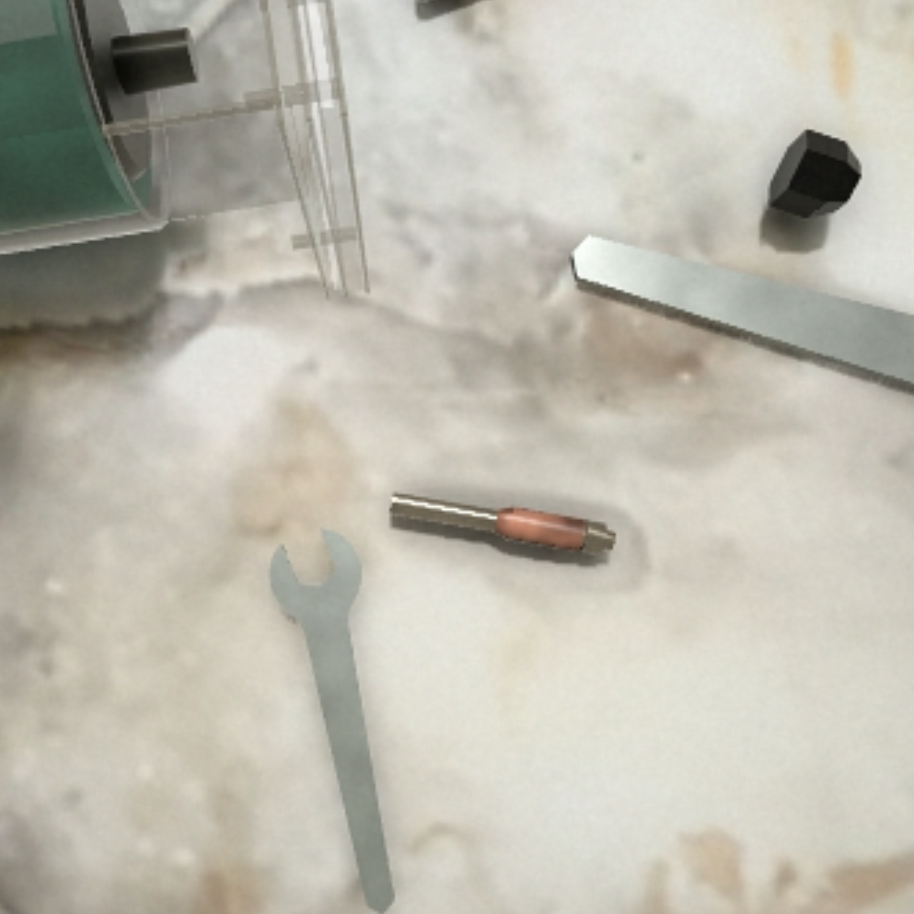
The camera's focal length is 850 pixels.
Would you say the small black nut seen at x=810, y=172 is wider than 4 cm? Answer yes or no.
No.

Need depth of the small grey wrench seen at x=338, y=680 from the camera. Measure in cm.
23 cm.

